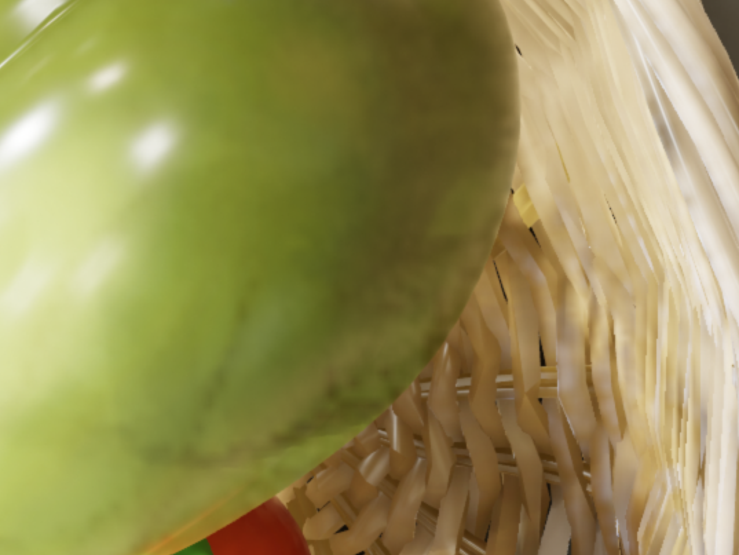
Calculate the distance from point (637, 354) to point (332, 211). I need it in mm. ~65 mm
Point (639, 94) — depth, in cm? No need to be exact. ~14 cm
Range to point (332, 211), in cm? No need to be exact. ~13 cm
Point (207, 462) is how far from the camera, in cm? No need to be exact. ~15 cm
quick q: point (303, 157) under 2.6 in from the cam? no
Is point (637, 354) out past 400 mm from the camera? no
